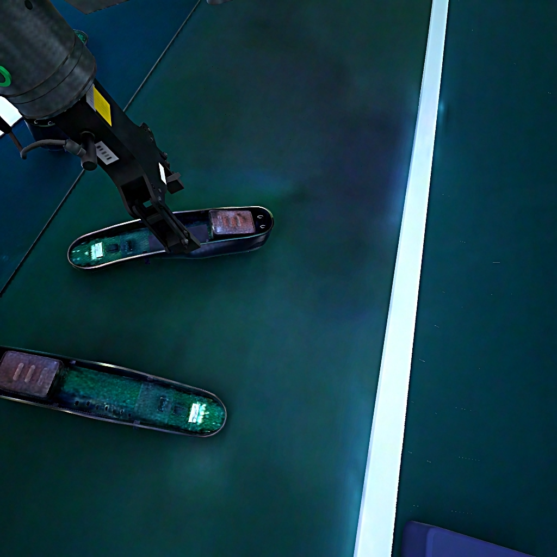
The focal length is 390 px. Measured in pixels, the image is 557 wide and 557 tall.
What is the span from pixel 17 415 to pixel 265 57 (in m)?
0.57

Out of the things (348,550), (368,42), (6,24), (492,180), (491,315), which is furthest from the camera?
(368,42)

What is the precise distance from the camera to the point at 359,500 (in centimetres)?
37.0

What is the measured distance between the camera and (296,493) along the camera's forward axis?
361 mm

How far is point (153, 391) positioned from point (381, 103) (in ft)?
1.79

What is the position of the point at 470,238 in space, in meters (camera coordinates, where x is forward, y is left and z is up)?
(0.539, -0.264, 0.055)

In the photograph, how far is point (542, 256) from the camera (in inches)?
21.89

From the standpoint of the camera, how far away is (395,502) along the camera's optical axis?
14.63 inches

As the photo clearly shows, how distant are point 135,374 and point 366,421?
23.3 centimetres

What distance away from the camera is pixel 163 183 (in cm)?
31.9

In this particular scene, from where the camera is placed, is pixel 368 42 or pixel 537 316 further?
pixel 368 42

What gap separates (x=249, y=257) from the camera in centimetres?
45.5

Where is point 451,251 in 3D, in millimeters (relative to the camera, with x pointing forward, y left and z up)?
(522, -229, 36)

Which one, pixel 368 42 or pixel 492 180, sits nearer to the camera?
pixel 492 180

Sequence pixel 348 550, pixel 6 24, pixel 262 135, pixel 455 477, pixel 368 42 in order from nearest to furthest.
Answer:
1. pixel 6 24
2. pixel 348 550
3. pixel 455 477
4. pixel 262 135
5. pixel 368 42

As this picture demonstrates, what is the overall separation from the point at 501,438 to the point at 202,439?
0.32 m

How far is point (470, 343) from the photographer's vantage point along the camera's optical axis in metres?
0.47

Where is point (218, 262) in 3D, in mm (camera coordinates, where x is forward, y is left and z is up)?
(443, 67, 18)

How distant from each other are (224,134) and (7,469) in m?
0.43

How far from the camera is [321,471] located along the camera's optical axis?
1.226ft

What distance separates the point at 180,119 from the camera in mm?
519

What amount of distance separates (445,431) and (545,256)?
1.028ft

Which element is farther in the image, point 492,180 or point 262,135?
point 492,180
